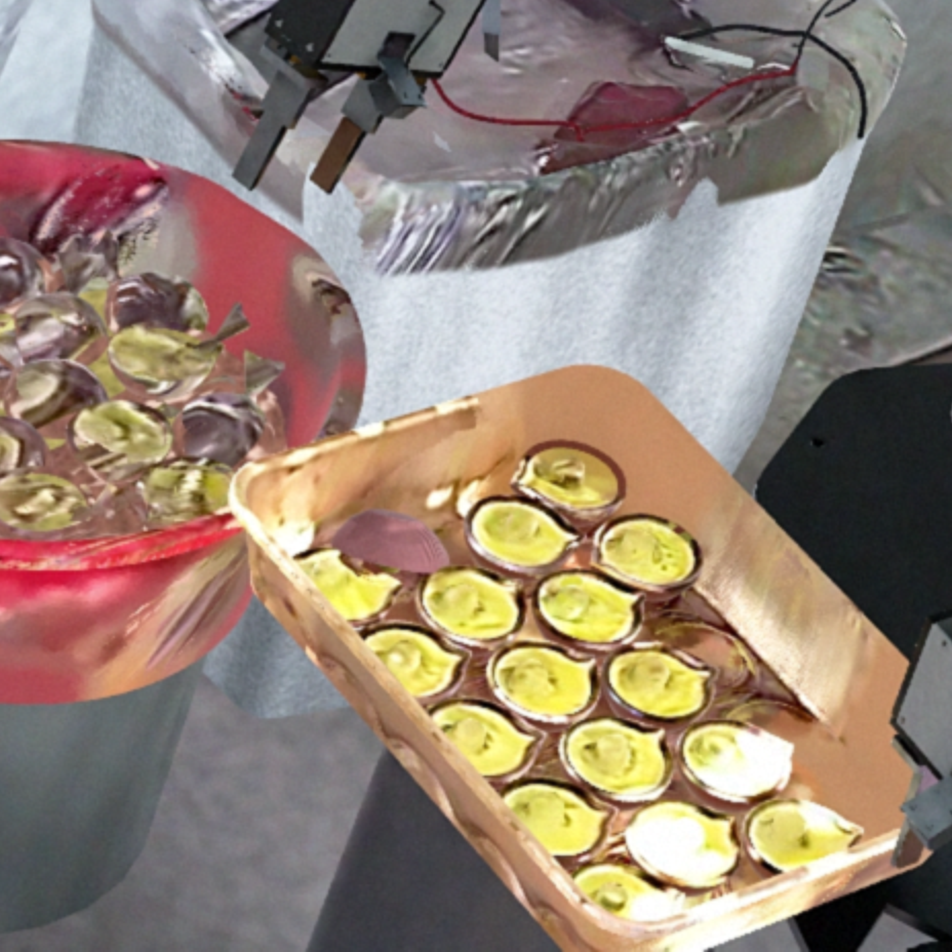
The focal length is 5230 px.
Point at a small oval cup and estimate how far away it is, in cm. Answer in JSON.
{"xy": [616, 548], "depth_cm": 326.5}
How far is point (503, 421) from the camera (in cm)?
329.4
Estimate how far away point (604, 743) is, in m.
3.109
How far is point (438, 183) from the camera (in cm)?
344.1
